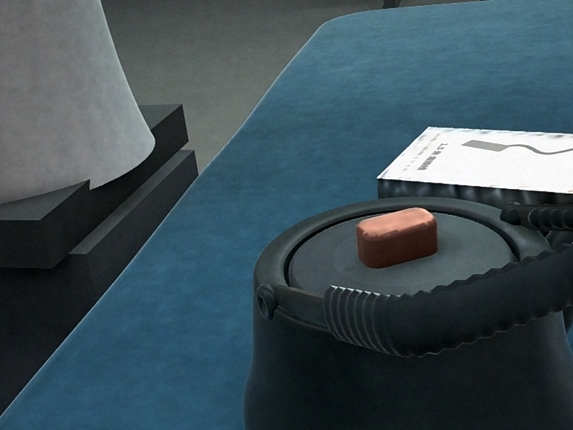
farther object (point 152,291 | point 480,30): point 480,30
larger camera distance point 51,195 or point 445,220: point 51,195
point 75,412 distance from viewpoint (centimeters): 28.6
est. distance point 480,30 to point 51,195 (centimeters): 43.3
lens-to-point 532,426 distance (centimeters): 20.2
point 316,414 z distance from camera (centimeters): 20.4
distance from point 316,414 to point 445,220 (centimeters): 7.0
